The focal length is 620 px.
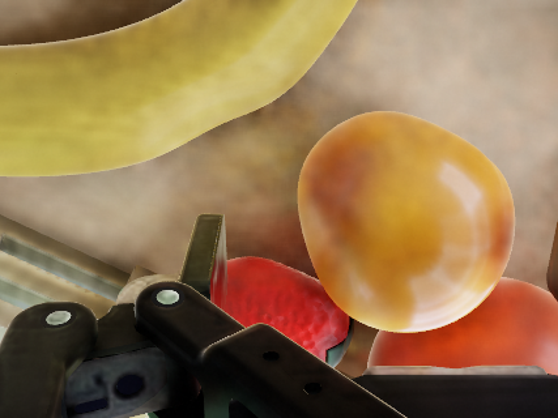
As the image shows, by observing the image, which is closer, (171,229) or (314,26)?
(314,26)

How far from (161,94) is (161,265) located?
79 millimetres

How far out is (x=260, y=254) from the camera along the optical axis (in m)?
0.21

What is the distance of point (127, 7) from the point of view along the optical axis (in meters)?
0.18

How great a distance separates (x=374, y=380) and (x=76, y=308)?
0.05 metres

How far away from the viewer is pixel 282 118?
0.20m

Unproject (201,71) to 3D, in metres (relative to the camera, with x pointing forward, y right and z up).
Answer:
(0.155, -0.019, 0.034)

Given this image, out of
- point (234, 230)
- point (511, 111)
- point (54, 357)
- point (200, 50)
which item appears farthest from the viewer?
point (234, 230)

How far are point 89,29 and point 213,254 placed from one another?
0.09 metres

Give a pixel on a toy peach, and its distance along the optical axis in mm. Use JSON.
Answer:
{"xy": [442, 234], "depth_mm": 144}

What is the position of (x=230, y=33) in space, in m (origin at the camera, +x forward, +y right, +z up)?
(0.152, -0.012, 0.043)

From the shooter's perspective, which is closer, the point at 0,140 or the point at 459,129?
the point at 0,140

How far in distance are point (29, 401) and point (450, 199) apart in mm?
98

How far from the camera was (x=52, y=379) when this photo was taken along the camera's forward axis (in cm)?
9.5

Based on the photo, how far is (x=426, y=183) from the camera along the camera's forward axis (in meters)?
0.14

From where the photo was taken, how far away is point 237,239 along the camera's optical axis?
0.700 ft

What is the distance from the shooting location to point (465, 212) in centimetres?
14.5

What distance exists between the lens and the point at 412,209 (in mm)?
144
